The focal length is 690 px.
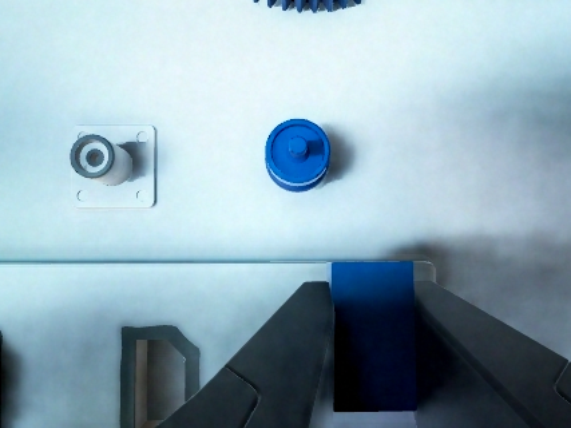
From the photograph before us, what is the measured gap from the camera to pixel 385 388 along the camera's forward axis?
9.6 cm

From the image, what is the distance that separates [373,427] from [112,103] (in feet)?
0.282

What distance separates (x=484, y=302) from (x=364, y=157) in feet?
0.131

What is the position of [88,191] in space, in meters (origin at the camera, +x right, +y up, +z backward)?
(-0.041, 0.005, -0.144)

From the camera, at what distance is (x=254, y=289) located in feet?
0.446

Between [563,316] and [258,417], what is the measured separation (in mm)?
101

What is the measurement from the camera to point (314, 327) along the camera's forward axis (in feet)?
0.280

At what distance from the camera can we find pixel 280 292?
13.6 centimetres

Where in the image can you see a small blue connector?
(290, 167)

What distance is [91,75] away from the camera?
0.484 ft

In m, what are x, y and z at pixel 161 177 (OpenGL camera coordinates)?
(-0.026, 0.008, -0.146)

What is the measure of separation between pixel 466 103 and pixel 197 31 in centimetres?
6.0

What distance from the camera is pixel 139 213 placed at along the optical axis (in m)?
0.146

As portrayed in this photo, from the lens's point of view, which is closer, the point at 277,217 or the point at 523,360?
the point at 523,360

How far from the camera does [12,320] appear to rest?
136mm

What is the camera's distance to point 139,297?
13.6 centimetres

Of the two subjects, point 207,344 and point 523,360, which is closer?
point 523,360
